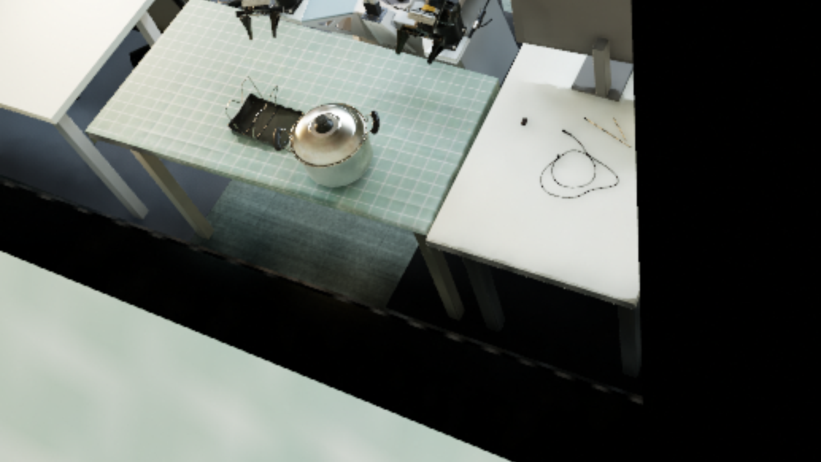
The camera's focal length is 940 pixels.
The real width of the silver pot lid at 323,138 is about 0.2 meters.
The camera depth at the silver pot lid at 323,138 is 2.6 meters.
